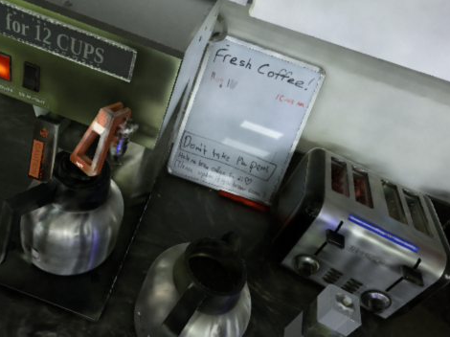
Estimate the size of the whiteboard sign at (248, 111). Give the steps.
True size: about 35.0 cm
Edge pixels: (221, 189), (270, 49)
Size in pixels = sqrt((270 - 221)^2 + (189 - 49)^2) = 148 px
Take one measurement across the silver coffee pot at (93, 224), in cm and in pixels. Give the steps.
True size: about 17.8 cm
Edge pixels: (4, 200), (121, 222)
Size in pixels = sqrt((121 - 4)^2 + (222 - 200)^2) = 119 px
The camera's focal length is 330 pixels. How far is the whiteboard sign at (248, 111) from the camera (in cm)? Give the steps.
Depth = focal length * true size / size in pixels = 330 * 35.0 / 148 = 78.0 cm
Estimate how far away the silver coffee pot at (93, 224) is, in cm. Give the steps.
Depth = focal length * true size / size in pixels = 330 * 17.8 / 119 = 49.4 cm
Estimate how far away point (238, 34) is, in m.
0.767
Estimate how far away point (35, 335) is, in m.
0.477
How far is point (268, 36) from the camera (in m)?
0.758
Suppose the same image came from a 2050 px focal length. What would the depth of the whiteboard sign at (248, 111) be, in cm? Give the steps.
Depth = focal length * true size / size in pixels = 2050 * 35.0 / 148 = 484.8 cm
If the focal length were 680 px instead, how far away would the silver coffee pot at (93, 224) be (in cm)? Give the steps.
Depth = focal length * true size / size in pixels = 680 * 17.8 / 119 = 101.7 cm
